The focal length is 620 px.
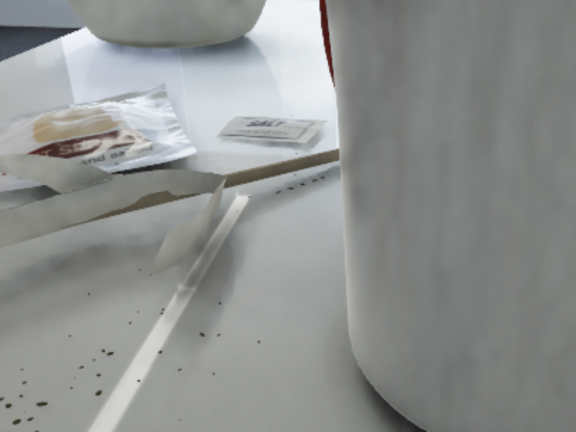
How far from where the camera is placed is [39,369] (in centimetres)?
13.0

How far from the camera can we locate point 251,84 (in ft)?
1.036

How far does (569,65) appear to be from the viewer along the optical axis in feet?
0.210

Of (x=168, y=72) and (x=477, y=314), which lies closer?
(x=477, y=314)

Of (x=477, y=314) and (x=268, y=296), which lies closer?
(x=477, y=314)

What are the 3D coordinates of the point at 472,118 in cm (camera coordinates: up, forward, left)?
(1.2, 7.3, -2.2)

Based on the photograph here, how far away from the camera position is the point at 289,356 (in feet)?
0.422

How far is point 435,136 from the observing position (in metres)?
0.078

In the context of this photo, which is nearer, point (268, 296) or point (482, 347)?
point (482, 347)

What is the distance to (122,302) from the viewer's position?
0.150 m

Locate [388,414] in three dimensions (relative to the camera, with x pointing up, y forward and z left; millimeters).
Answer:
(-37, 112, -19)

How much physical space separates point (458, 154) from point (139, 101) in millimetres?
219

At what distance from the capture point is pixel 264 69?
343mm

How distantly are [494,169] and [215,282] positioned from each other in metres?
0.095

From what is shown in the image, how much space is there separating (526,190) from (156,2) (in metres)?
0.317

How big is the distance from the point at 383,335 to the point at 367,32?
1.98 inches

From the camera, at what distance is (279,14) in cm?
49.2
